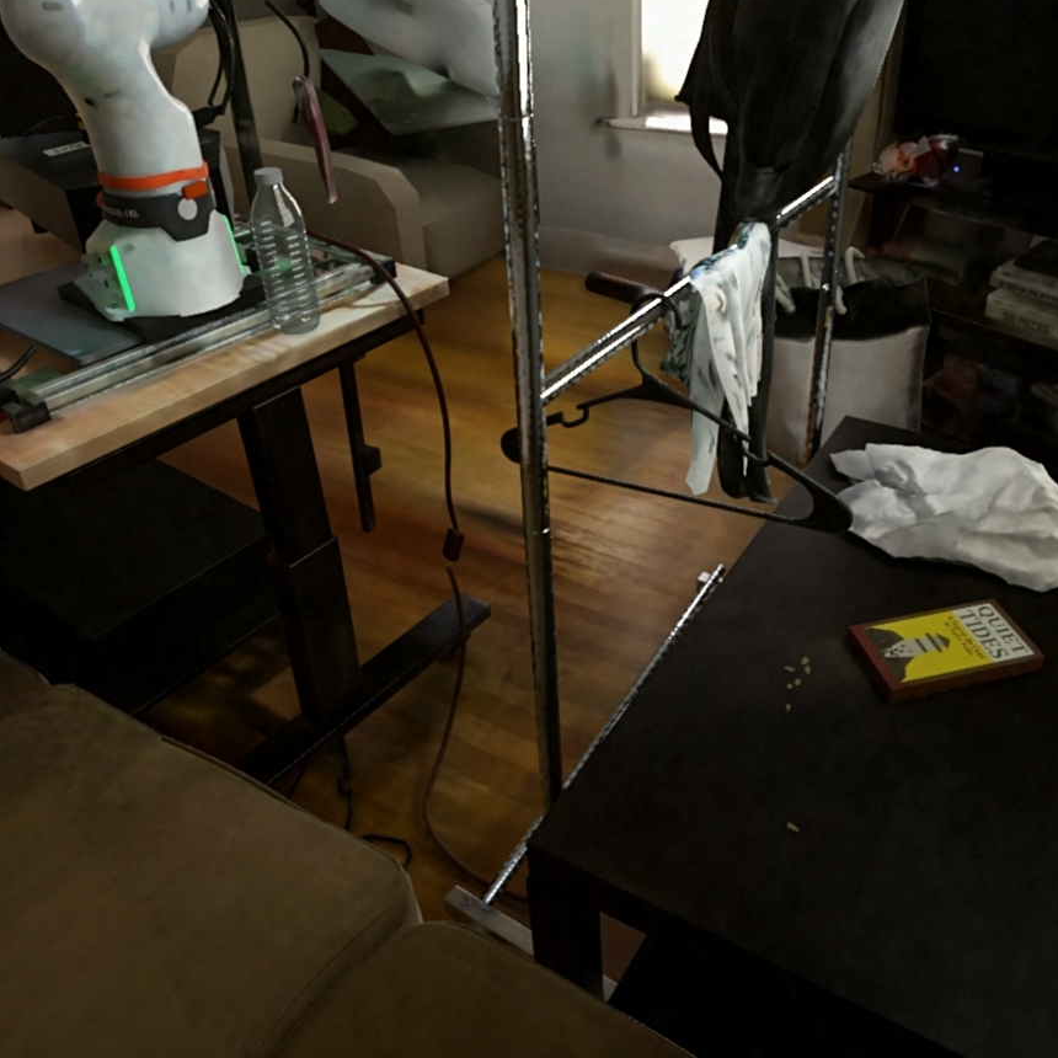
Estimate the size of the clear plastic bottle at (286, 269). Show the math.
Real size ≈ 18.3 cm
Edge pixels: (269, 184), (299, 334)
Size in the image = sqrt((299 - 269)^2 + (334 - 184)^2) = 153 px
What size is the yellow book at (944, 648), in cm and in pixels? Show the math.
Real size ≈ 19.3 cm
Edge pixels: (864, 665), (1024, 633)
Size in the image = sqrt((1024 - 864)^2 + (665 - 633)^2) = 163 px
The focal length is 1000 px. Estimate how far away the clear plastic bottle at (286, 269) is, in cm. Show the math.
Distance = focal length * real size / size in the image = 1000 * 18.3 / 153 = 119.6 cm
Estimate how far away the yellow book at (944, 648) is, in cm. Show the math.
Distance = focal length * real size / size in the image = 1000 * 19.3 / 163 = 118.4 cm
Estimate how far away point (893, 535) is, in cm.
129.7
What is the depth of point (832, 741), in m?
1.037
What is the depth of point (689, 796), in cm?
97.9
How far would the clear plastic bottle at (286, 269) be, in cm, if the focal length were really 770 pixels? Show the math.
Distance = focal length * real size / size in the image = 770 * 18.3 / 153 = 92.1 cm
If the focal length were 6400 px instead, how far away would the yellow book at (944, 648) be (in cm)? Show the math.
Distance = focal length * real size / size in the image = 6400 * 19.3 / 163 = 757.8 cm
